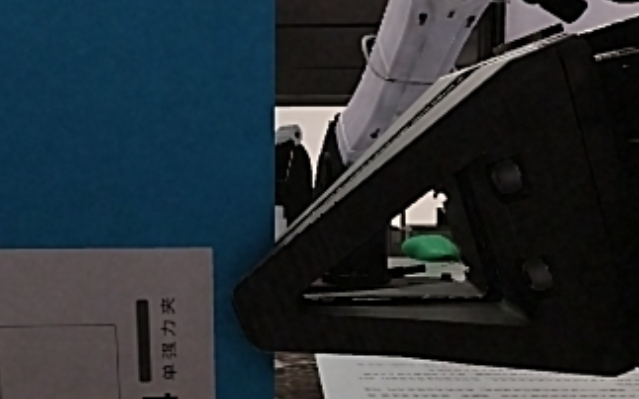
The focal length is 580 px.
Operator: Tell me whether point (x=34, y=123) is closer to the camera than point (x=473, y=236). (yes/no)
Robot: yes
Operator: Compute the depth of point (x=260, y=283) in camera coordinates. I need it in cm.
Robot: 12.8 cm from the camera.
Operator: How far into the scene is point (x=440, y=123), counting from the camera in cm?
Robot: Point (x=440, y=123) sits about 11.7 cm away.
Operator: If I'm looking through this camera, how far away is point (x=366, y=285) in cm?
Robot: About 53.5 cm.
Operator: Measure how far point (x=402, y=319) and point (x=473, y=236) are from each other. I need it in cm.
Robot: Close to 3.1 cm.
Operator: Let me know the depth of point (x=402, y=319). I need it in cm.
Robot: I'd estimate 12.7 cm.
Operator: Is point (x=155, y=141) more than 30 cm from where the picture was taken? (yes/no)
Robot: no
